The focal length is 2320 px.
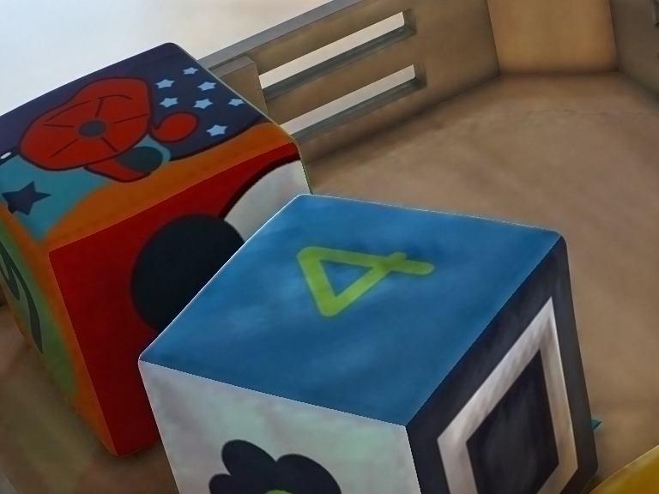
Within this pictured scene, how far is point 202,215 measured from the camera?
62.8cm

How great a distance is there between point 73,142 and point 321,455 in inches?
5.93

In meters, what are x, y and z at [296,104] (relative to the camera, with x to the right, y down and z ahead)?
(-0.011, -0.046, 0.752)

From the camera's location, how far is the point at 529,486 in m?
0.573

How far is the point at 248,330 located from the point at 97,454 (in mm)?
120

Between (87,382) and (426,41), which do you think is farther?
(426,41)

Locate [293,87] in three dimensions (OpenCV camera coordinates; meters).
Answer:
(-0.012, -0.051, 0.750)

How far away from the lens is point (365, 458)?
0.533 m

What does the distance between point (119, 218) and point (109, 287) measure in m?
0.019

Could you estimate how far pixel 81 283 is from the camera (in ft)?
2.029

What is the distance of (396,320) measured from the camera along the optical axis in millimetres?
551

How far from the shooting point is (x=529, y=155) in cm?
74.4

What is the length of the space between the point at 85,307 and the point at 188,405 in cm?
7.6

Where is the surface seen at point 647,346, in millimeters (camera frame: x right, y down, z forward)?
(90, 28, 653)

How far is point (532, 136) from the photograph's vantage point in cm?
75.3

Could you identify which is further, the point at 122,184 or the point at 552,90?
the point at 552,90

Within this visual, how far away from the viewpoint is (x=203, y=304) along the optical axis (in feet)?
1.875

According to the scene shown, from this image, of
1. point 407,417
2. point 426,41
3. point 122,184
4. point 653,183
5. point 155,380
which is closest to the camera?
point 407,417

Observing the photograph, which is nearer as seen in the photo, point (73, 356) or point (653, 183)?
point (73, 356)

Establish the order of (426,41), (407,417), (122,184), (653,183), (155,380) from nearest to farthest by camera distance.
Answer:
1. (407,417)
2. (155,380)
3. (122,184)
4. (653,183)
5. (426,41)

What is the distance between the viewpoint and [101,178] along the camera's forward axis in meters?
0.632

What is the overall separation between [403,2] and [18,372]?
0.575 ft

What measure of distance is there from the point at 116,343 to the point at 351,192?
5.46 inches
